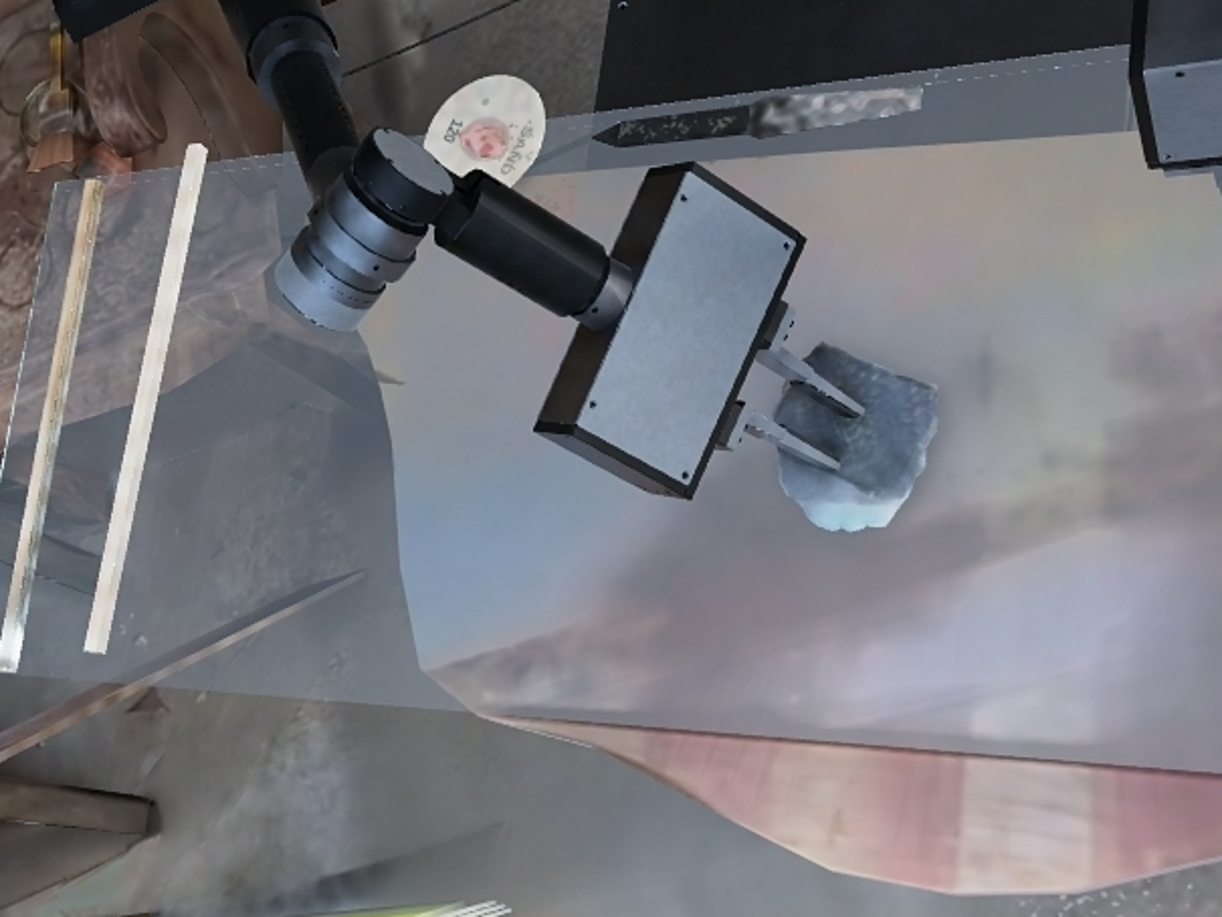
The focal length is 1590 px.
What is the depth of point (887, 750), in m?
0.874
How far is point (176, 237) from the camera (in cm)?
120.0
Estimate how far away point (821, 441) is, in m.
0.914
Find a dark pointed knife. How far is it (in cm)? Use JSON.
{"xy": [792, 108], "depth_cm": 97.5}
